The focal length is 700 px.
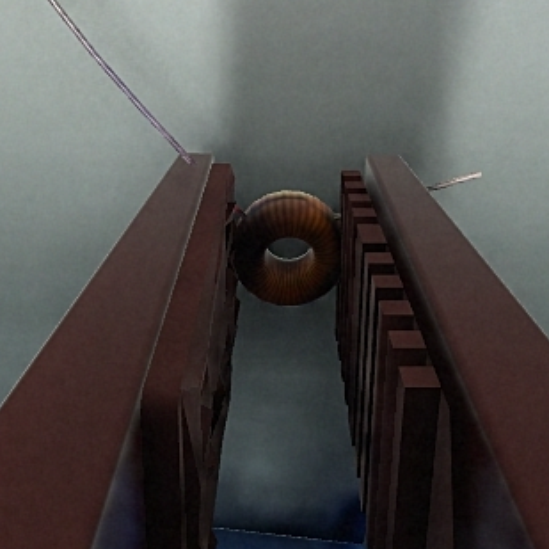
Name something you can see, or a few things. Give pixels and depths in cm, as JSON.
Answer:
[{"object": "coil", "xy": [301, 217], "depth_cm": 7.2}]

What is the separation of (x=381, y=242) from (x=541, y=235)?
4.8cm

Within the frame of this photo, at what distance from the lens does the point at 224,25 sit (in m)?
0.08

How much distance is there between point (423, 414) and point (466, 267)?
14mm

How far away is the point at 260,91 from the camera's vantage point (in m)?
0.09

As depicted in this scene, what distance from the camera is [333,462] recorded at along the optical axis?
119 millimetres

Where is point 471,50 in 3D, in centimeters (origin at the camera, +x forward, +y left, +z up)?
(8.2, -2.4, 2.7)

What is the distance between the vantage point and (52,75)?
0.278 ft

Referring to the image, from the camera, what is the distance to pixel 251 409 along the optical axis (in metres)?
0.11

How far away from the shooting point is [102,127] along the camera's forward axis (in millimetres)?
88

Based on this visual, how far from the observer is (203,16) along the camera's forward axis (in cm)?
8.0

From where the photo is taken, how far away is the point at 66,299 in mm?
102

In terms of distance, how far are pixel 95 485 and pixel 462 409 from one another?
0.02 metres

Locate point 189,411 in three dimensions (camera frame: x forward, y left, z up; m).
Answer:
(0.039, 0.005, -0.007)
